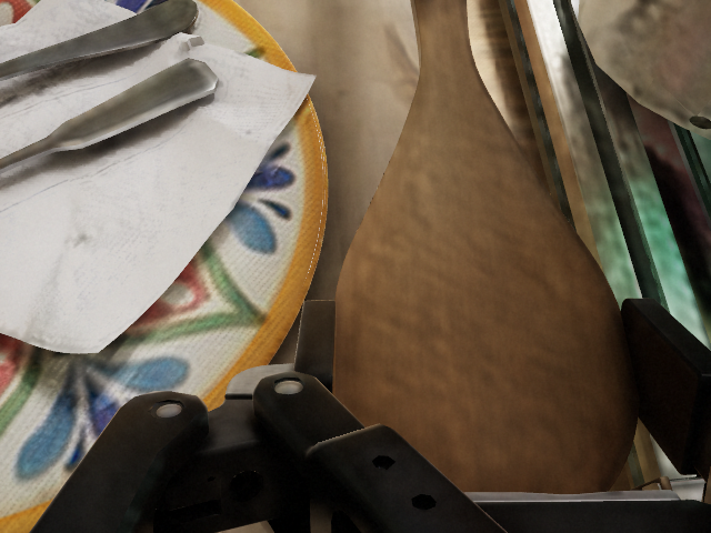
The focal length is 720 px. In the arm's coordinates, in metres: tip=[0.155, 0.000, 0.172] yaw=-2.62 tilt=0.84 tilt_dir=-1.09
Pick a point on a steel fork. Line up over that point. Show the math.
Steel fork: at (143, 26)
Where the gripper would land: (417, 428)
Error right in the image ≈ -0.110 m
Error up in the image ≈ 0.168 m
Image right, in the arm's axes = (cos(yaw), sin(yaw)) = (cos(-2.62), sin(-2.62)) = (-0.867, -0.498)
Image up, in the arm's axes = (-sin(yaw), cos(yaw)) = (0.498, -0.867)
Move = error right × image right + error up × image up = -0.110 × (-0.867, -0.498) + 0.168 × (0.498, -0.867) = (0.179, -0.091) m
New position = tip + move = (0.155, 0.000) + (0.179, -0.091) = (0.334, -0.091) m
Length of the move = √(0.179² + (-0.091)²) = 0.201 m
Already lined up (within 0.02 m)? 0.201 ≥ 0.02, so no
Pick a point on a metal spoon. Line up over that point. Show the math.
Metal spoon: at (177, 83)
Where the gripper would land: (417, 428)
Error right in the image ≈ -0.093 m
Error up in the image ≈ 0.134 m
Image right, in the arm's axes = (cos(yaw), sin(yaw)) = (cos(-2.62), sin(-2.62)) = (-0.867, -0.498)
Image up, in the arm's axes = (-sin(yaw), cos(yaw)) = (0.498, -0.867)
Move = error right × image right + error up × image up = -0.093 × (-0.867, -0.498) + 0.134 × (0.498, -0.867) = (0.147, -0.070) m
New position = tip + move = (0.155, 0.000) + (0.147, -0.070) = (0.302, -0.070) m
Length of the move = √(0.147² + (-0.070)²) = 0.163 m
Already lined up (within 0.02 m)? 0.163 ≥ 0.02, so no
